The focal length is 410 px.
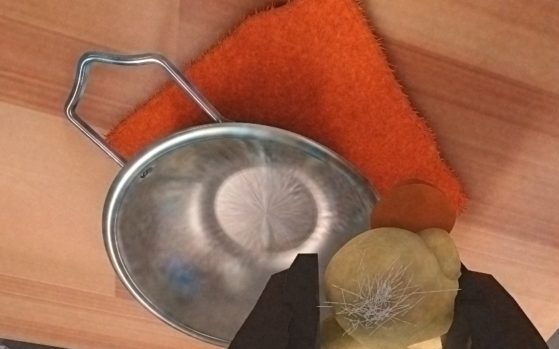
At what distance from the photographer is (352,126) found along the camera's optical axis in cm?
13.9

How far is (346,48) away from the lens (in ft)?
0.419

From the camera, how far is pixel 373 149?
5.58 inches

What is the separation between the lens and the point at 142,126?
150mm

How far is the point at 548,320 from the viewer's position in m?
0.178

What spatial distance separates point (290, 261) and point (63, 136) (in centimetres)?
9.7

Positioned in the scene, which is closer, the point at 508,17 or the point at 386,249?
the point at 386,249

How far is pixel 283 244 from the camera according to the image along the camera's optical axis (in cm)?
16.8

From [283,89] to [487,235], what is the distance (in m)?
0.104

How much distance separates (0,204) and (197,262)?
84 mm

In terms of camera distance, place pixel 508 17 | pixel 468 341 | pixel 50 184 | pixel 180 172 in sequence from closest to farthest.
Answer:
pixel 468 341
pixel 508 17
pixel 180 172
pixel 50 184

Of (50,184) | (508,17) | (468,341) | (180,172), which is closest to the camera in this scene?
(468,341)

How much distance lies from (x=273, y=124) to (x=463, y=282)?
3.27 inches

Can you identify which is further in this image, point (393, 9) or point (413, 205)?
point (393, 9)

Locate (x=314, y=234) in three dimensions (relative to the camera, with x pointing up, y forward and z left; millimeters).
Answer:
(-25, 163, -15)

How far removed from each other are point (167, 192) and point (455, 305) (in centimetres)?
10.8

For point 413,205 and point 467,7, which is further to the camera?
point 467,7

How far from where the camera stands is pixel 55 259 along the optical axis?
19.5 centimetres

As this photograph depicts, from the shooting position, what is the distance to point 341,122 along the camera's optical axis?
13.9 cm

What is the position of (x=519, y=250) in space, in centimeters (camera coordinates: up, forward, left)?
(-3.3, 16.1, -10.5)

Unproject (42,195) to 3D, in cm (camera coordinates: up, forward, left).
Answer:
(-1.0, 17.9, 9.3)

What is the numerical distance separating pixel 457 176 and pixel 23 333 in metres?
0.228

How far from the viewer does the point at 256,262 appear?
173mm
